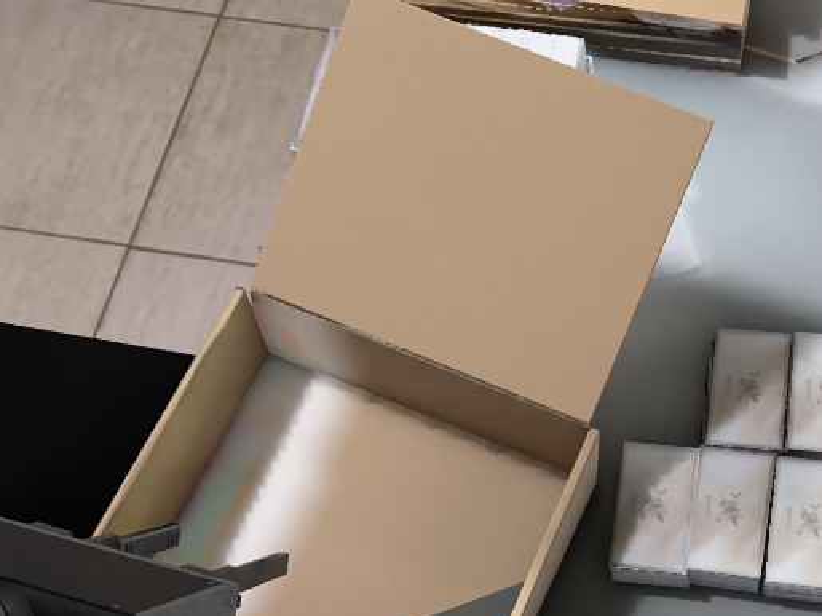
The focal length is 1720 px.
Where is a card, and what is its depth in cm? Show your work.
Pixel: (655, 535)
Edge pixels: (616, 503), (692, 511)
Size in the image = sqrt((692 - 616)**2 + (511 - 503)**2) = 76 px
Physical size ~ 5.0 cm
Distance from the camera = focal length * physical size / size in the image = 1720 * 5.0 / 76 = 113.2 cm
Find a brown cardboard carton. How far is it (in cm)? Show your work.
Pixel: (288, 409)
Edge pixels: (240, 287), (598, 449)
Size in the image = sqrt((598 - 240)**2 + (449 - 287)**2) = 393 px
Physical size ~ 26.1 cm
Distance from the camera = focal length * physical size / size in the image = 1720 * 26.1 / 393 = 114.2 cm
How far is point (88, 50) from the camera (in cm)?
255.6
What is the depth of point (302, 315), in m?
1.12
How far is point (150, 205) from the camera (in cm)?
241.1
